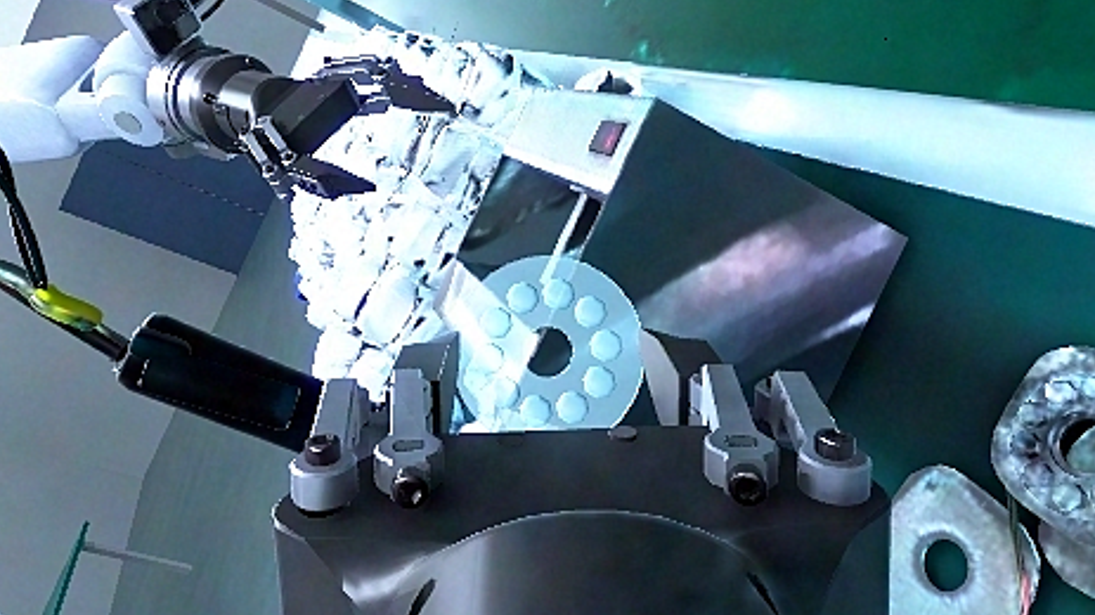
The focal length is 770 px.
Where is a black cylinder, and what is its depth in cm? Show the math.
Location: (183, 355)
Edges: (208, 420), (236, 345)
Span in pixels = sqrt((236 - 208)**2 + (420 - 345)**2) = 80 px
Actual span ~ 3.6 cm
Distance from the camera = focal length * actual span / span in pixels = 770 * 3.6 / 80 = 34.6 cm
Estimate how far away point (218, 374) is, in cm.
35.2
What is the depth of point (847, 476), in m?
0.111
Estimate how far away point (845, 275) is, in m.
0.333
